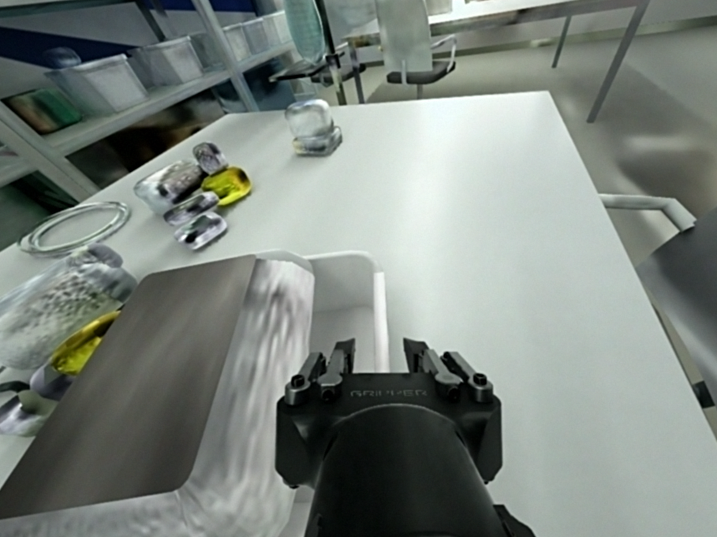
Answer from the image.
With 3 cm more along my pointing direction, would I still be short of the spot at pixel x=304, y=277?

No.

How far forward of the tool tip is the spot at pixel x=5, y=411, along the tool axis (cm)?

5.6

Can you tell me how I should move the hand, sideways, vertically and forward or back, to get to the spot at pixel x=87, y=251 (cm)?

left: 40.8, up: 8.3, forward: 14.0

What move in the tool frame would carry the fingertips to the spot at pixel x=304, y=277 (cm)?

left: 7.1, up: 5.3, forward: 1.7

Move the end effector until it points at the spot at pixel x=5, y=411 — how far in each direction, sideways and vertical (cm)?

left: 38.6, down: 8.6

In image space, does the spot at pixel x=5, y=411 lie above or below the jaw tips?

Below.

